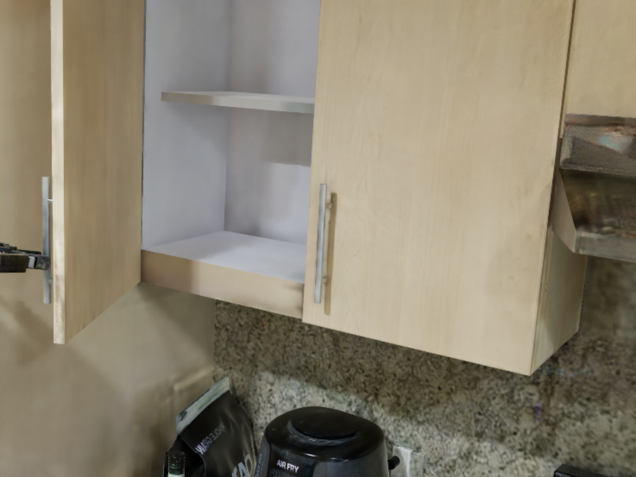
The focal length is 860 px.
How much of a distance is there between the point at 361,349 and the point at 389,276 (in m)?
0.430

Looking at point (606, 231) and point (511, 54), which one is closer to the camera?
point (606, 231)

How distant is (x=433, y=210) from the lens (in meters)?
1.357

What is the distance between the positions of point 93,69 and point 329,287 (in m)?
0.532

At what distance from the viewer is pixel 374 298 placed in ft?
4.703

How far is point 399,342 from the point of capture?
55.99 inches

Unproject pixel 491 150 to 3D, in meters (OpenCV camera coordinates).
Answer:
(0.259, -0.131, 1.296)

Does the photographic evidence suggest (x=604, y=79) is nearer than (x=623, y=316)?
Yes

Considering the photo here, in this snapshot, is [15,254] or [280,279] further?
[280,279]

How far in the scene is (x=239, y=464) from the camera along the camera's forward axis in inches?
73.30

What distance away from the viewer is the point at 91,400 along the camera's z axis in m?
1.672

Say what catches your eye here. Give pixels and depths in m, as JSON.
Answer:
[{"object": "cabinet door", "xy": [87, 224], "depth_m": 1.384}]

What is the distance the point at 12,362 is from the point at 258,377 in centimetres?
62.8

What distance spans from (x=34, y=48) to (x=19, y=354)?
1.738ft

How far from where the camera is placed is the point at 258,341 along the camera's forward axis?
1940mm

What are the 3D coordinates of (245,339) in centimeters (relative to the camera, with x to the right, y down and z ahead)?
(-16.6, 23.1, 195.8)

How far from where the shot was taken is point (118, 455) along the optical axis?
176.8 centimetres

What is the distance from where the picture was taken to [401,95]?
4.446 feet
